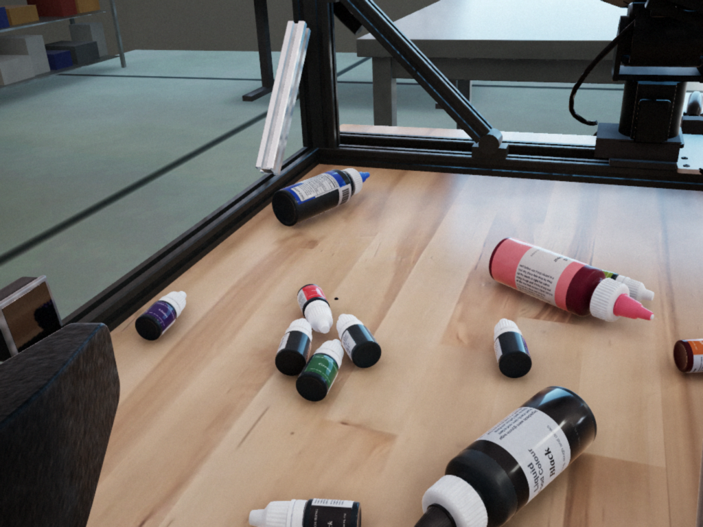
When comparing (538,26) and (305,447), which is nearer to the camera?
(305,447)

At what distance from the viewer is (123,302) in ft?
1.59

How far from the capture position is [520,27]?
1756 mm

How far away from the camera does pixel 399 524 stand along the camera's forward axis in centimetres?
31.3

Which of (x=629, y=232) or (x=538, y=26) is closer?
(x=629, y=232)

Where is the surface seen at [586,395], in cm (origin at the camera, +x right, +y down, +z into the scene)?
(13.5, 7.6, 39.2)

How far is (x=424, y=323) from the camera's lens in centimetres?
47.0

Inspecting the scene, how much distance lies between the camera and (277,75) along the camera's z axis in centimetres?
71.0

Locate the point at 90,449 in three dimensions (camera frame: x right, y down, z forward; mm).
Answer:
(-26, 18, 68)

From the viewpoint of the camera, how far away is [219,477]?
0.34 meters

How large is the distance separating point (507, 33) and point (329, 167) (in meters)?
1.07

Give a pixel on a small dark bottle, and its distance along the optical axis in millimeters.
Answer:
[357, 342], 418 millimeters

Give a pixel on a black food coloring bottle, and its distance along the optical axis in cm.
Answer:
(532, 433), 31.4 cm

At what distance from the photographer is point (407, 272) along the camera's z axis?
540 mm

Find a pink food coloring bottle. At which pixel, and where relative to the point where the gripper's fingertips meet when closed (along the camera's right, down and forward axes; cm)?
(569, 278), offset (13.5, -0.2, 38.1)

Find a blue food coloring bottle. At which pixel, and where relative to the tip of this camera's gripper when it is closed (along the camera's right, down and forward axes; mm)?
(298, 206), offset (-59, -64, 542)

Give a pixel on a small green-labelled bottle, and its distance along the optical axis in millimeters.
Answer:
[313, 383], 391 millimeters

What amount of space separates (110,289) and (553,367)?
309mm

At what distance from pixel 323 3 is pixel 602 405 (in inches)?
20.24

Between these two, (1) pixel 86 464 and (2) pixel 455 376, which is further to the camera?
(2) pixel 455 376

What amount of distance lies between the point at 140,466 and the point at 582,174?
53.3 cm

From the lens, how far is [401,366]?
1.394 feet
